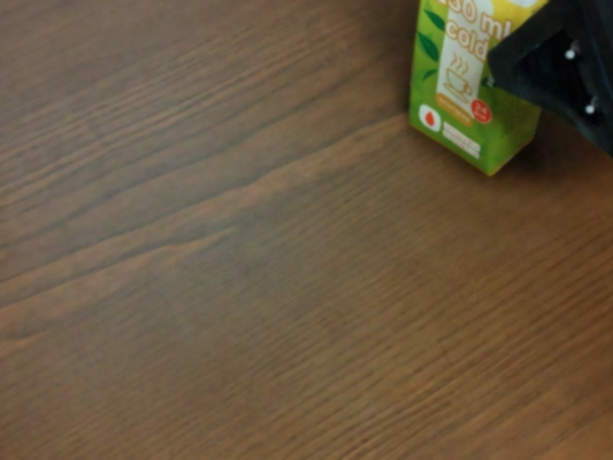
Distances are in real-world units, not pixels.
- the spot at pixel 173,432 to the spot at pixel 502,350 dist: 0.147 m
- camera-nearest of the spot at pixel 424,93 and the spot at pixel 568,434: the spot at pixel 568,434
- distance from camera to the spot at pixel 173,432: 0.371 m
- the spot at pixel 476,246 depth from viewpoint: 0.423 m
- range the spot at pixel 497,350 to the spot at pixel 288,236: 0.111 m
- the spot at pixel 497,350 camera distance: 0.392 m
